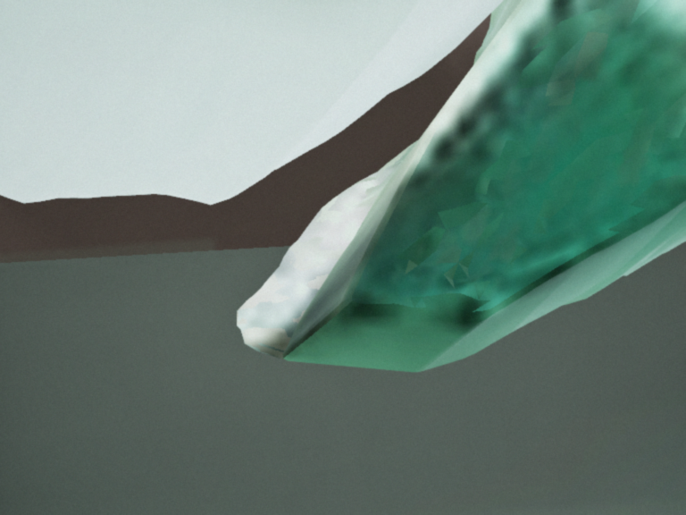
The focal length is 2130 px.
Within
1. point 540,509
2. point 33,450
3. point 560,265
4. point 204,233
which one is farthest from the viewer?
point 540,509

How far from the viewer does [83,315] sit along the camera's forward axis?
0.482m

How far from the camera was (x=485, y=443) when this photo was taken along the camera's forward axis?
1.752 feet

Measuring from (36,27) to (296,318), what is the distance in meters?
0.119

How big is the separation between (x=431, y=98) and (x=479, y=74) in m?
0.057

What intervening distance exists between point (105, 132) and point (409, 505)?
0.648ft

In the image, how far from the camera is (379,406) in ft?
1.700

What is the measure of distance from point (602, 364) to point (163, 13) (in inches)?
7.61

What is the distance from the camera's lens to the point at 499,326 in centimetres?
44.0

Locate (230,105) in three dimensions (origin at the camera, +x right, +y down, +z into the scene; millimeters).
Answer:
(-20, -27, 374)

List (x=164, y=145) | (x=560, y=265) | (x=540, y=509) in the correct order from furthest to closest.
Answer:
(x=540, y=509) > (x=560, y=265) > (x=164, y=145)

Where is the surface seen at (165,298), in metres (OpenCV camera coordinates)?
(-0.040, 0.009, 0.480)

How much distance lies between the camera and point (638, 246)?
437 millimetres

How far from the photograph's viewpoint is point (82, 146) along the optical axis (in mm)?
389

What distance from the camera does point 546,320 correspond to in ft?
1.633

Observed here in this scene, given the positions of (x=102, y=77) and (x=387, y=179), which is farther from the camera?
(x=387, y=179)

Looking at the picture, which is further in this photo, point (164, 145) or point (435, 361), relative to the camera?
point (435, 361)

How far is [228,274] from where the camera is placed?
0.475 metres

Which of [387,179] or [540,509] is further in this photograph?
[540,509]

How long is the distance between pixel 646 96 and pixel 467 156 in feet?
0.127

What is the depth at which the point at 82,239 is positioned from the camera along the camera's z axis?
0.469m

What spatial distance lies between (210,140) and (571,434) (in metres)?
0.183

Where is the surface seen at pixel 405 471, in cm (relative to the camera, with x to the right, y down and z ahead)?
(1.6, 5.4, 54.1)
